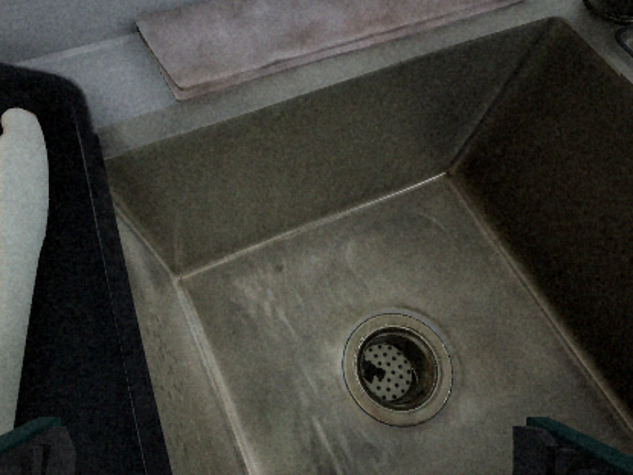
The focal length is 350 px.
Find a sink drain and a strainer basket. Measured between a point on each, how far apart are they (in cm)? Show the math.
Sink drain: at (435, 402), depth: about 33.9 cm
Strainer basket: at (398, 388), depth: about 38.6 cm
Offset in the image plane: about 2.1 cm
Depth offset = 38.6 - 33.9 = 4.7 cm
Straight-line distance = sqrt(offset in the image plane^2 + depth offset^2) = sqrt(2.1^2 + 4.7^2) = 5.1 cm
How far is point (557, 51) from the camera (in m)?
0.278
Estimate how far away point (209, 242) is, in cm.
33.5
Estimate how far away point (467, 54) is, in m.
0.263
